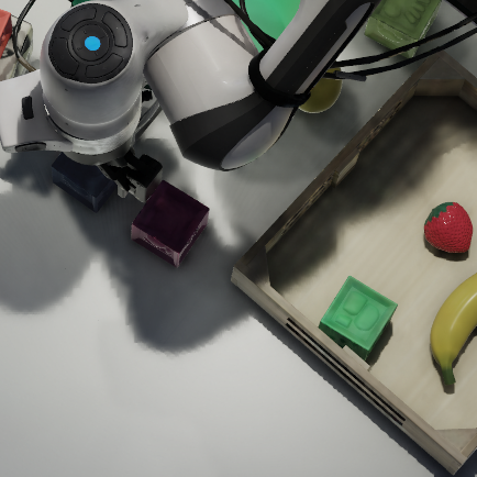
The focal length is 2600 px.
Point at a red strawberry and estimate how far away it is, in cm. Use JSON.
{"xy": [450, 232], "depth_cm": 247.5}
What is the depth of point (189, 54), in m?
2.193
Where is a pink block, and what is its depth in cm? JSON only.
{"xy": [173, 237], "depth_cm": 246.0}
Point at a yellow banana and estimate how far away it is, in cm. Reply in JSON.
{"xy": [444, 352], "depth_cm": 245.3}
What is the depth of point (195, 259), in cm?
250.6
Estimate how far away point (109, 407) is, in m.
2.463
